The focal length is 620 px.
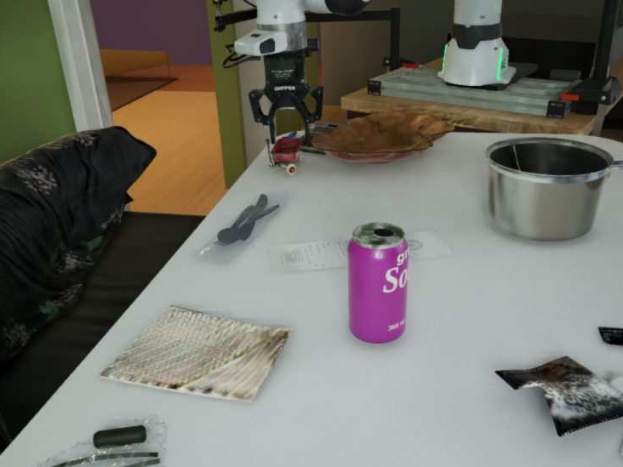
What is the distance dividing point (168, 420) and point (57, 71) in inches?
47.74

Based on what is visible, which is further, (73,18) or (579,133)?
(73,18)

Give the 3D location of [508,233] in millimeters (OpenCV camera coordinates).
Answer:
(287, 0, 902)

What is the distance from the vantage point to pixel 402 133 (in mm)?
1311

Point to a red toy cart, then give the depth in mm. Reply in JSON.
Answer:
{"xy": [292, 150], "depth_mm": 1232}

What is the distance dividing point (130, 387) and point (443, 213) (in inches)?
22.21

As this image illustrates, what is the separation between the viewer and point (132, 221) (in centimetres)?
152.7

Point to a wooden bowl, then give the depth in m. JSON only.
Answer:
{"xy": [376, 134], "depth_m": 1.314}

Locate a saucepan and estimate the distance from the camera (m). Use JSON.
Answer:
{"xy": [543, 213], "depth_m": 0.855}

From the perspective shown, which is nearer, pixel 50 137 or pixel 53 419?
pixel 53 419

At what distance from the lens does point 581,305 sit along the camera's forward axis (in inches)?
28.79

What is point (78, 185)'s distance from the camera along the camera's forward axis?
1.34m

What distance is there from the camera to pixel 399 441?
0.55 metres

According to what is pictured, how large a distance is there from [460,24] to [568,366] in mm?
1098

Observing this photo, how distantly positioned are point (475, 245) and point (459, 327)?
0.21 meters

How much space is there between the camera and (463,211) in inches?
39.04

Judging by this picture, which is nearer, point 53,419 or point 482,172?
point 53,419

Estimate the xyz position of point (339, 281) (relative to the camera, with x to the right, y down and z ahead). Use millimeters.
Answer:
(36, 63, 803)

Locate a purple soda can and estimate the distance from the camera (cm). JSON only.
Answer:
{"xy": [376, 312], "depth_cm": 65.2}

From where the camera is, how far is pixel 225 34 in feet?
9.25

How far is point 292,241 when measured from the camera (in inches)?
36.09
